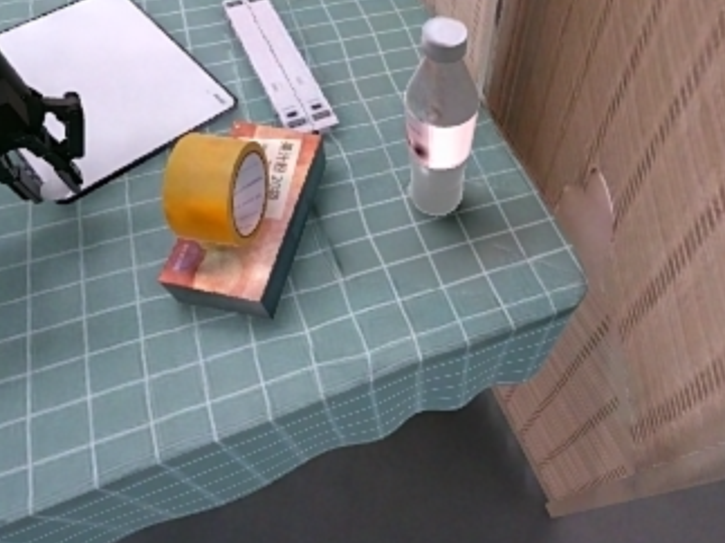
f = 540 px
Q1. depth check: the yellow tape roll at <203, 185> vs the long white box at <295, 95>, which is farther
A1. The long white box

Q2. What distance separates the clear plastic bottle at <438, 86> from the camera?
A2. ~0.43 m

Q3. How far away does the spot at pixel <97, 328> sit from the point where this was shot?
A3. ~0.55 m

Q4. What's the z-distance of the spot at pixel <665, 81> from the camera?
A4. ~0.36 m

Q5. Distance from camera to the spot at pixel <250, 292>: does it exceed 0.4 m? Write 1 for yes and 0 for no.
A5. 1

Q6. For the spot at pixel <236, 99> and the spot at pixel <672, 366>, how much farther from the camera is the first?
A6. ~0.19 m

